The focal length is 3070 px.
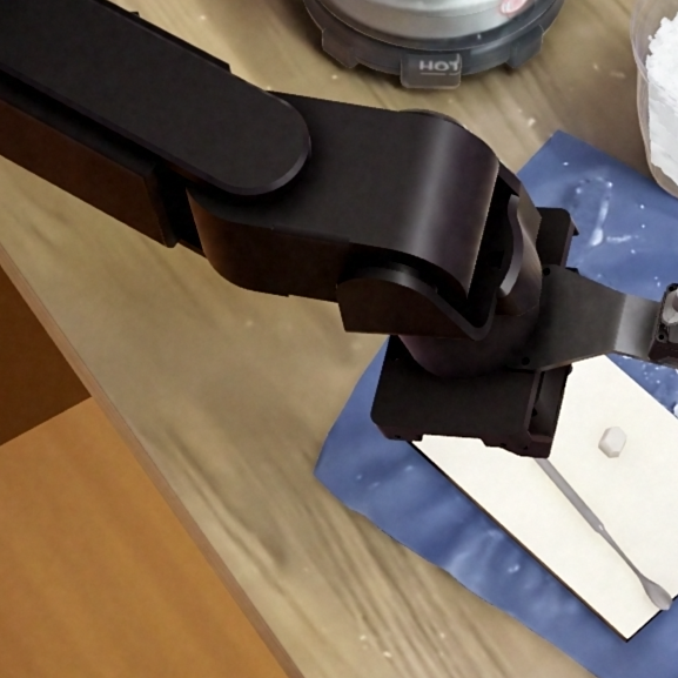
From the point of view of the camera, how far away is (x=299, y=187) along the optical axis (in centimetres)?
113.9

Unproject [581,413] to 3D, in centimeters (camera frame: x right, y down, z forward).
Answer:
(11.4, 3.5, 144.6)

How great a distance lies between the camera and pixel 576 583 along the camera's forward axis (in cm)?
140.0

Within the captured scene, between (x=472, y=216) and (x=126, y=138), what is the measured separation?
132mm

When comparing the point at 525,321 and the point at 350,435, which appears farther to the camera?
the point at 350,435

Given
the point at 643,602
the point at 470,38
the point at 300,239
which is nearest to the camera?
the point at 300,239

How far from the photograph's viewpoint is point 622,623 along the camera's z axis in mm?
1390

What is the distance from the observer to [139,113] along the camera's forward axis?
114.6 centimetres

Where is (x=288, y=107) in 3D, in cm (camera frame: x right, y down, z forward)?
(-1.9, -8.6, 114.1)

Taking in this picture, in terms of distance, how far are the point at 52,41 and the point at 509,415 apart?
22.9 centimetres

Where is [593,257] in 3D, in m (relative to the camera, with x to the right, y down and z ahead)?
(0.124, -0.040, 1.497)

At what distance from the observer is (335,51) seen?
5.077 feet

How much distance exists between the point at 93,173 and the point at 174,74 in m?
0.05

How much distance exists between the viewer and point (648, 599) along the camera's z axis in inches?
54.95

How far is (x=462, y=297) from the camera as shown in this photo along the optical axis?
1147 mm

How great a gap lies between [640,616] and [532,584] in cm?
5.2

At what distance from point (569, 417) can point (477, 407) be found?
0.798 ft

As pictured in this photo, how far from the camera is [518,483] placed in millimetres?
1426

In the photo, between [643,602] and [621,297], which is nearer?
[621,297]

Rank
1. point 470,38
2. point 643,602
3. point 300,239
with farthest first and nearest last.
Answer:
point 470,38
point 643,602
point 300,239

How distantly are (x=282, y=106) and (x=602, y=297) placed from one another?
158 mm

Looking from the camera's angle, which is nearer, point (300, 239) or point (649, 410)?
point (300, 239)

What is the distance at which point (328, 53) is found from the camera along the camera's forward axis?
1.55m
